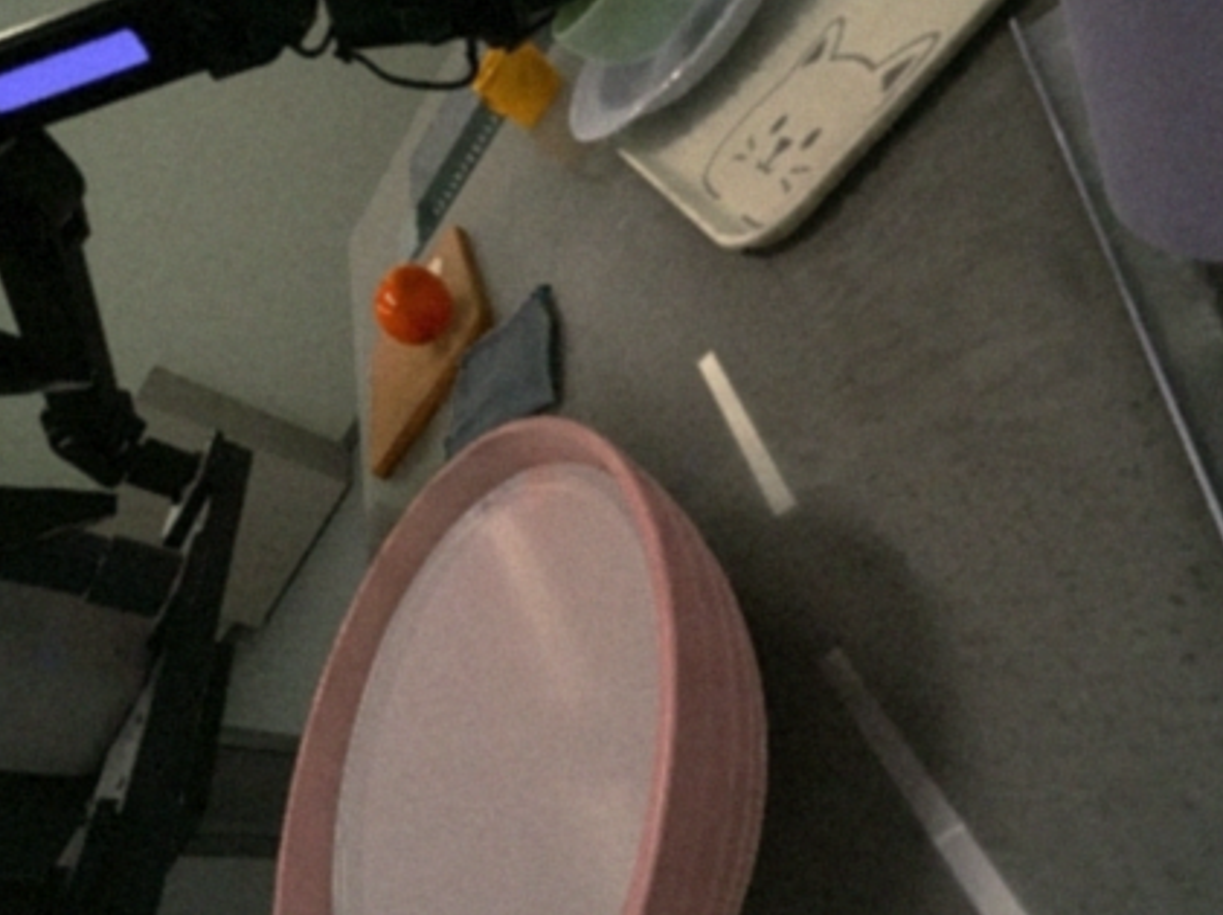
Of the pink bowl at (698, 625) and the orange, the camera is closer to the pink bowl.
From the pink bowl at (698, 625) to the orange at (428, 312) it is 51.0 cm.
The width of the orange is 7.0 cm.
